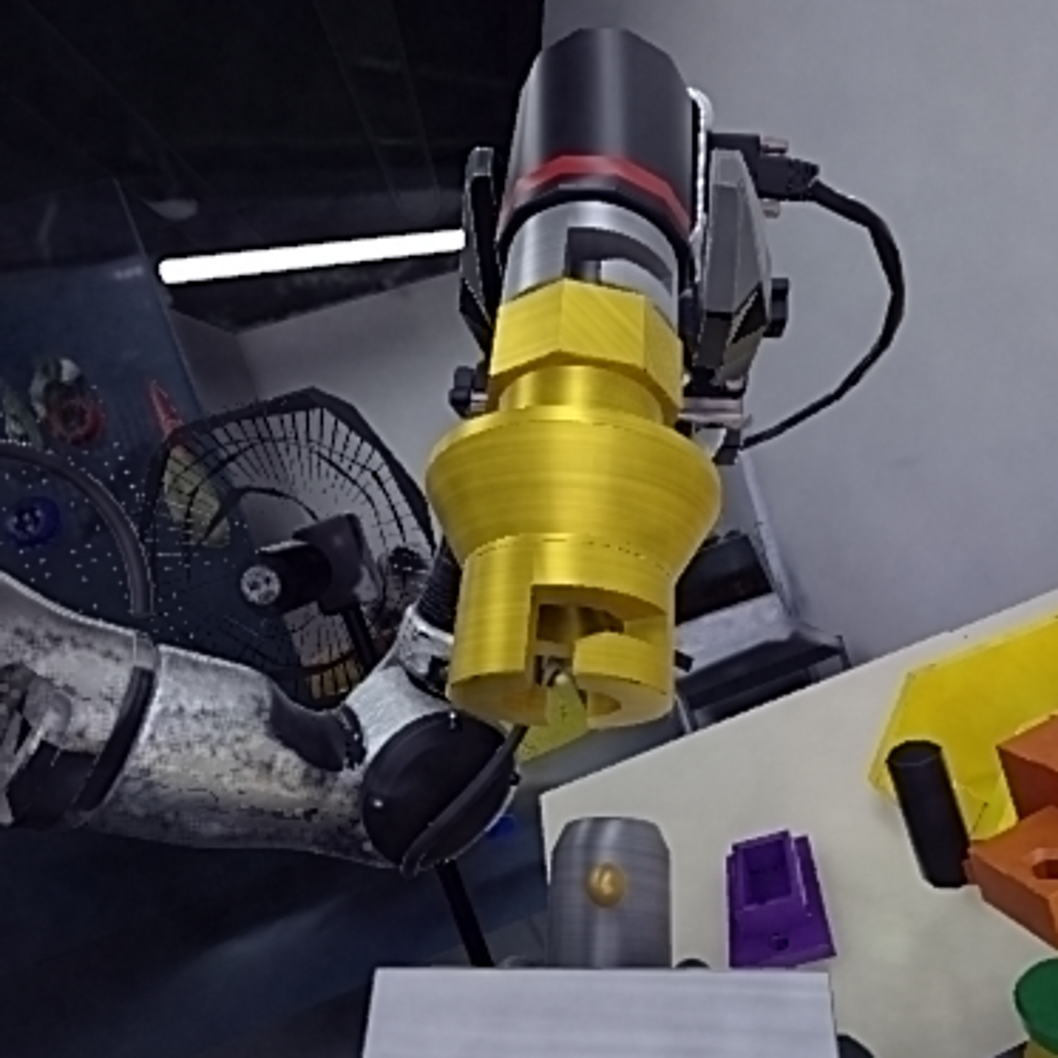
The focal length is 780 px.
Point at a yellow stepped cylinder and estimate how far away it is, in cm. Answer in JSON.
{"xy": [580, 375], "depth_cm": 11.2}
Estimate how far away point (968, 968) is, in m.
0.34
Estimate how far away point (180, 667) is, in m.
0.27
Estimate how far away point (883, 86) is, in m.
1.20
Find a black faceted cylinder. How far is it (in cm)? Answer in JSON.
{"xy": [582, 100], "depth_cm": 13.4}
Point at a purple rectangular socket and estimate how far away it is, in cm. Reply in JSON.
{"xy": [761, 880], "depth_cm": 44.7}
